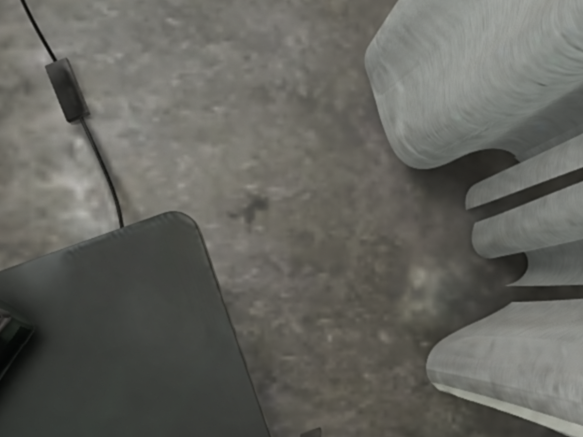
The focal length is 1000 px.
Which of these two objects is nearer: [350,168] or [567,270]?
[567,270]

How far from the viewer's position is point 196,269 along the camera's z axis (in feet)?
2.184

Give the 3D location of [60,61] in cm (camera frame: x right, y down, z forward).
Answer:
(-33.9, -23.0, 145.5)

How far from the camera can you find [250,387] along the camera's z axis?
66.1cm

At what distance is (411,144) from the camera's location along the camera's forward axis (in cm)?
131.2

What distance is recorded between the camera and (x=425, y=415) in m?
1.444

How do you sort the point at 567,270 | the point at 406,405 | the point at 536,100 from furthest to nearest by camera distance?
the point at 406,405, the point at 567,270, the point at 536,100

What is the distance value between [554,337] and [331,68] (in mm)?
626

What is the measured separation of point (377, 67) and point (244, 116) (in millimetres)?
222

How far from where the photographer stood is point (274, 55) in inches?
58.20

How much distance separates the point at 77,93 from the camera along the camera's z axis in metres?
1.452

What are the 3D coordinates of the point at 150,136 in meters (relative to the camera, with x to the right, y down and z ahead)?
(-0.208, -0.121, 1.471)

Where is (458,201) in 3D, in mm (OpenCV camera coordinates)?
(245, -25, 1463)

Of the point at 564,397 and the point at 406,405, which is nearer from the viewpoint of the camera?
the point at 564,397

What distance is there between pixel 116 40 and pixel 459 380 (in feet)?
2.307

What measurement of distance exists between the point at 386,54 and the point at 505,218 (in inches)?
10.62

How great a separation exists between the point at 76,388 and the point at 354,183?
0.854m

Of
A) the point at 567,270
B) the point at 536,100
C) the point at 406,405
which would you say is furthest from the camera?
the point at 406,405

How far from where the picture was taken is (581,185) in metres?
0.894

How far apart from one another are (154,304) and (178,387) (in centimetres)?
5.6

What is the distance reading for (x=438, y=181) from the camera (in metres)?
1.465

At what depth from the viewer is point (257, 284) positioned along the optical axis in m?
1.457
